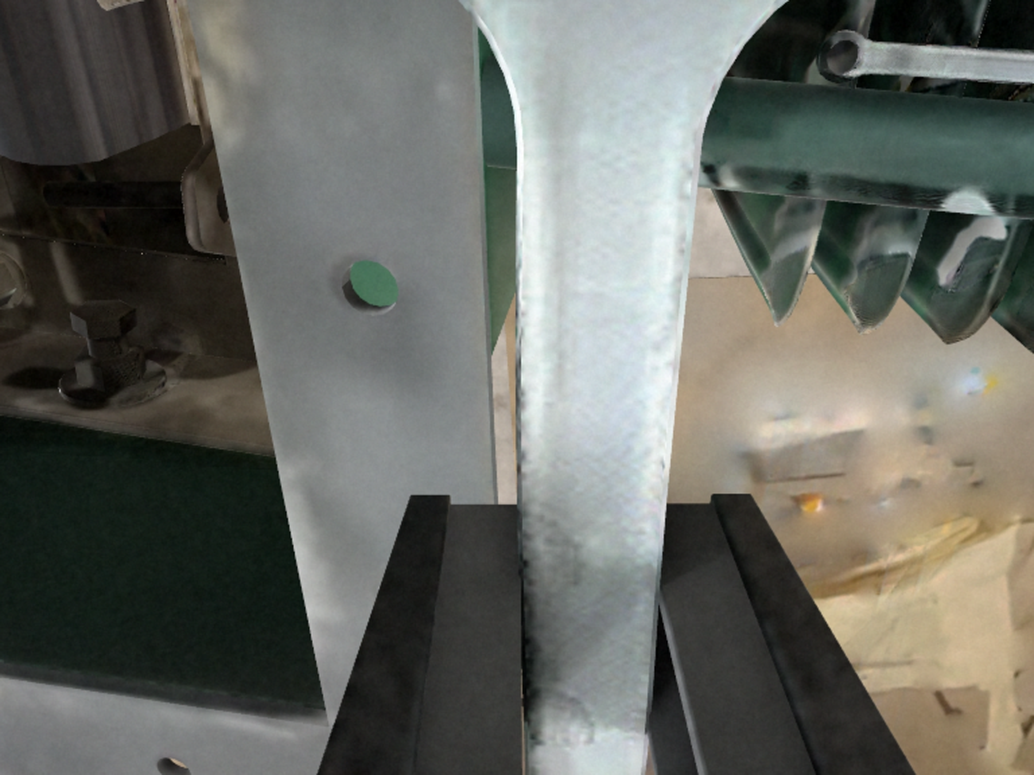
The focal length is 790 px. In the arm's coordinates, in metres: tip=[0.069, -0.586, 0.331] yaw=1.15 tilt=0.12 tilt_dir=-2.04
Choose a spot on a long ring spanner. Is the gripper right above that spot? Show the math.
Long ring spanner: pixel (898, 55)
Spot straight below the gripper: (613, 149)
Gap right in the image ≈ 0.112 m
Gap up in the image ≈ 0.036 m
Image right, in the arm's axes = (cos(yaw), sin(yaw)) = (cos(1.15), sin(1.15)) = (0.408, 0.913)
Image up, in the arm's axes = (-sin(yaw), cos(yaw)) = (-0.913, 0.408)
Move = gap right * image right + gap up * image up = 0.112 * (0.408, 0.913) + 0.036 * (-0.913, 0.408) = (0.013, 0.117) m
Target = tip + move = (0.069, -0.586) + (0.013, 0.117) = (0.082, -0.469) m
Length of the move = sqrt(0.013^2 + 0.117^2) = 0.118 m
Lined up (within 0.02 m)? 0.118 >= 0.02, so no
